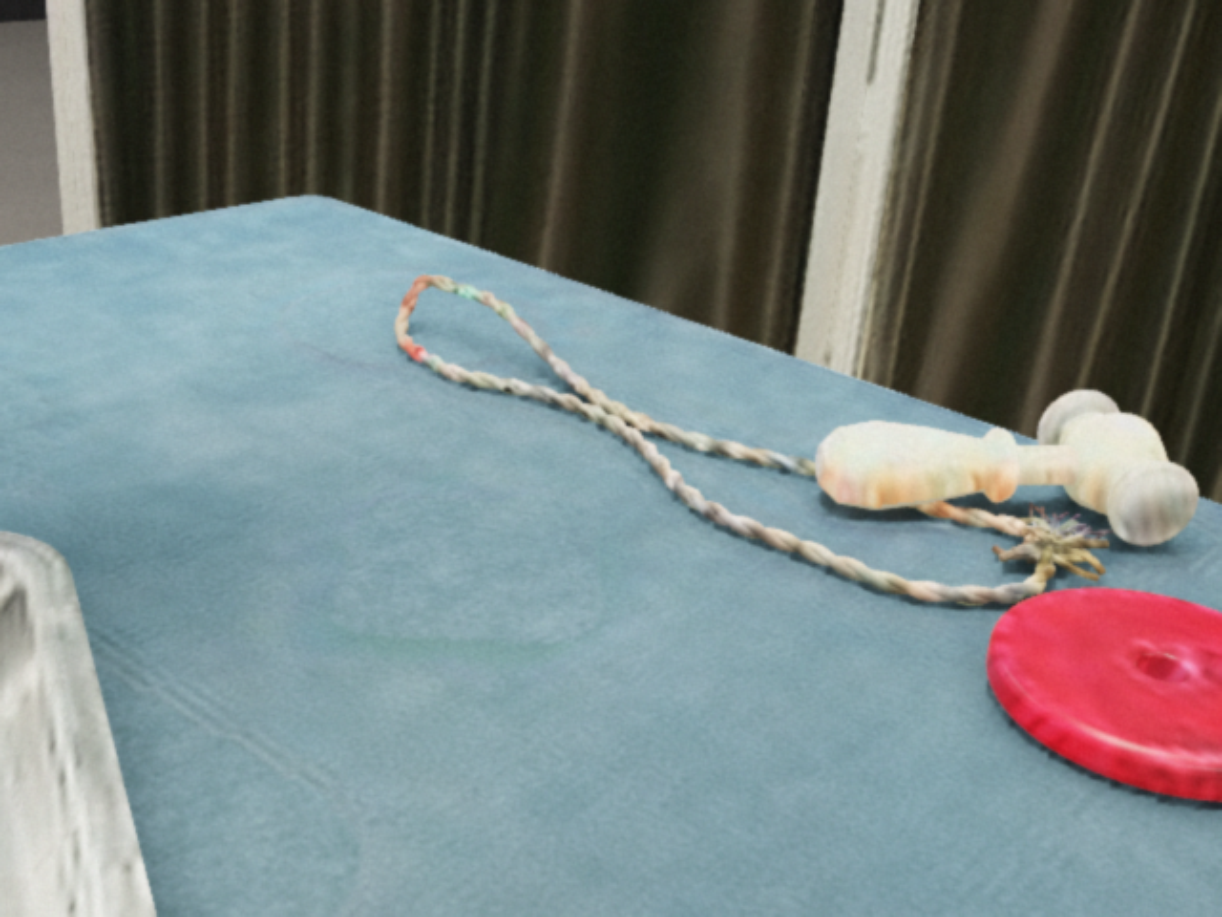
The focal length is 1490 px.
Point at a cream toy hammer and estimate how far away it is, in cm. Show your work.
Location: (1108, 478)
Edges: (834, 430), (1193, 478)
Size in pixels = √((1193 - 834)² + (478 - 430)²) = 362 px
True size ≈ 12.2 cm
Distance from the camera = focal length · true size / size in pixels = 1490 · 12.2 / 362 = 50.2 cm
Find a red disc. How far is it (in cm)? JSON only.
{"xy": [1161, 711], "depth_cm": 40.2}
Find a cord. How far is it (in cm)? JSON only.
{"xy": [1064, 539], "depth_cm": 50.6}
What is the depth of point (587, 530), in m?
0.504
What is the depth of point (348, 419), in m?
0.575
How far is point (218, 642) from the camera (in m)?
0.422
